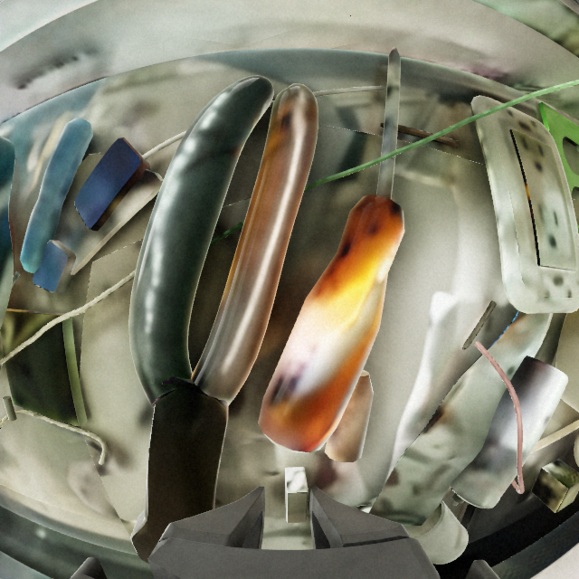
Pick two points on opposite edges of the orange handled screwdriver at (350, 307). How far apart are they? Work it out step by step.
Physical size ≈ 2.8 cm
Opposite edges: (311, 290), (380, 320)
Size in pixels = √((380 − 311)² + (320 − 290)²) = 75 px
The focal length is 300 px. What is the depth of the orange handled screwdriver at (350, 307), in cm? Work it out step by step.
Depth = focal length × physical size ÷ size in pixels = 300 × 2.8 ÷ 75 = 11.2 cm
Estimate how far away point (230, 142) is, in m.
0.10
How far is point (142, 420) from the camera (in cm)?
12.6
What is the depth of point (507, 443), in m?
0.10
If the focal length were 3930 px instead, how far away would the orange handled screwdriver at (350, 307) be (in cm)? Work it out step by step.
Depth = focal length × physical size ÷ size in pixels = 3930 × 2.8 ÷ 75 = 146.7 cm
